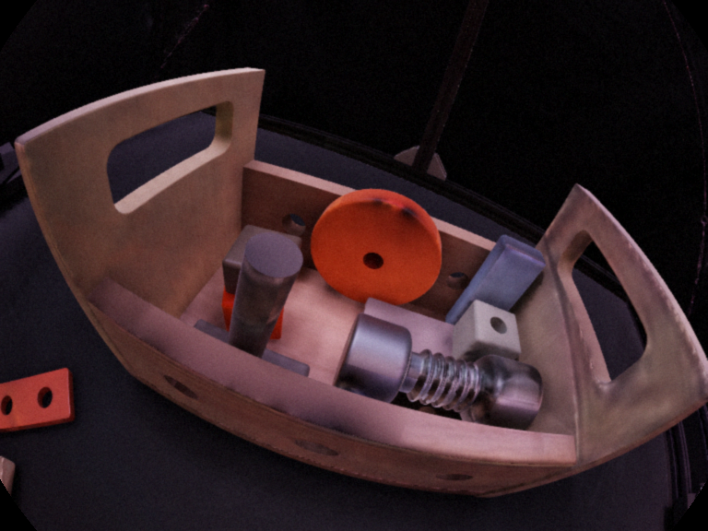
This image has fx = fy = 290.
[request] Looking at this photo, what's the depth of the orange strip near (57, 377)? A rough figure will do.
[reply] 9 cm.
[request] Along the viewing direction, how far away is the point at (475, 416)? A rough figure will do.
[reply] 10 cm.
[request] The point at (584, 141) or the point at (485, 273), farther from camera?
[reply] The point at (584, 141).
